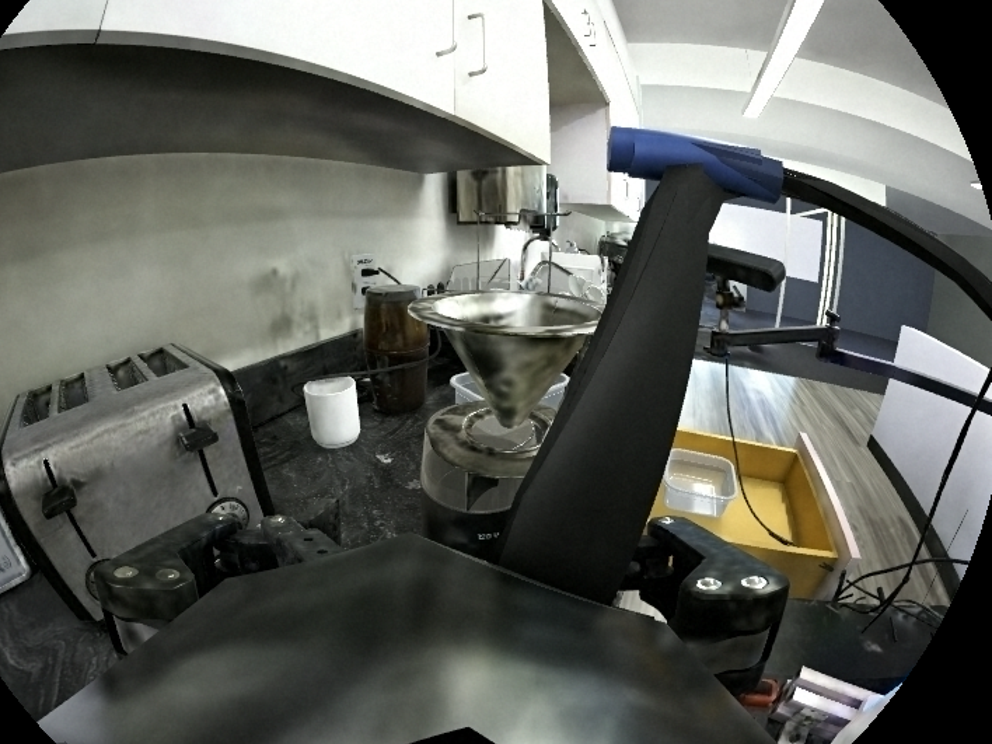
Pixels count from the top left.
For the fingers to line up with the metal cone coffee dripper, the hand should shift 1.2 inches right.
The Euclidean distance from the gripper fingertips to point <369, 460> is 15.0 inches.
To center point <468, 450> on the tool axis, the gripper moves 0.5 inches right and 1.0 inches up.
To aim the arm at point <58, 482>, jog it 11.8 inches left and 0.9 inches down.
